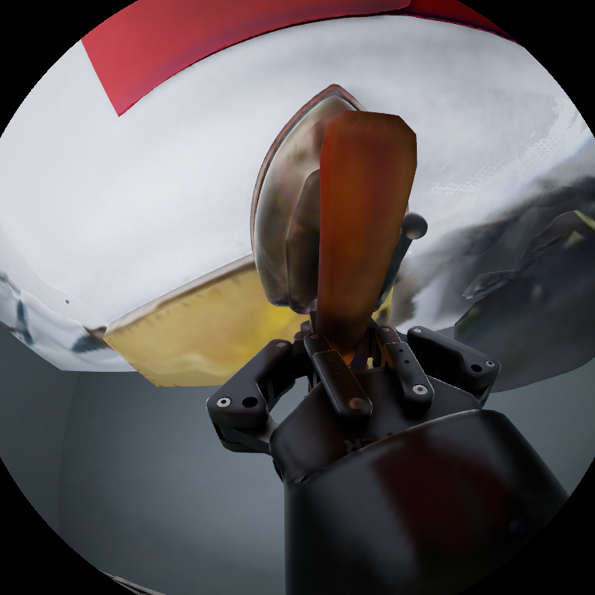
[request] Of pixel 546,272 and pixel 345,338, which has the smaller depth?
A) pixel 345,338 B) pixel 546,272
[reply] A
[request] what is distance of the clothes iron at 311,198 to the camera
A) 121 millimetres B) 473 millimetres C) 239 millimetres D) 936 millimetres
[reply] A
[request] Of the two, pixel 213,397 and pixel 243,277, which is closest to the camera?
A) pixel 213,397 B) pixel 243,277
[reply] A
[request] Along the viewing direction, how far away is pixel 266,265?
A) 349 millimetres B) 249 millimetres C) 178 millimetres
[reply] C
[request] closer to camera: pixel 554,353 or pixel 305,456?
A) pixel 554,353 B) pixel 305,456
[reply] B
